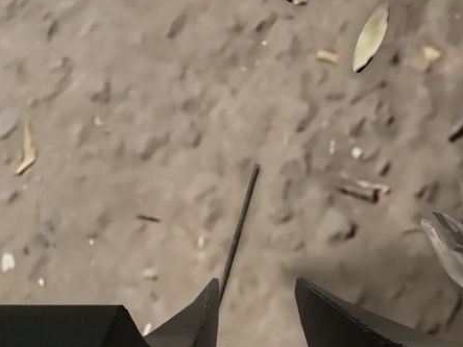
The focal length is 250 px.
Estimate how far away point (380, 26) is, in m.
0.197
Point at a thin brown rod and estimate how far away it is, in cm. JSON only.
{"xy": [245, 208], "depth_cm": 18.8}
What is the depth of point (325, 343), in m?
0.086
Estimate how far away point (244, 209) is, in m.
0.188
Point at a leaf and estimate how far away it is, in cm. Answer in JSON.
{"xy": [367, 34], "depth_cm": 19.7}
